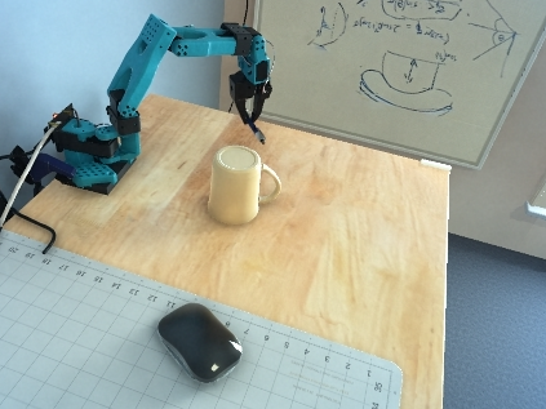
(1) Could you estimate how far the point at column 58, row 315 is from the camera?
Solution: Approx. 56.8 centimetres
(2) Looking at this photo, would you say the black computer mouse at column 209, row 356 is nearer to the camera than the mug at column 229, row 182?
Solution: Yes
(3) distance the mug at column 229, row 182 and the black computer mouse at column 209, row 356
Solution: Approx. 25.0 centimetres
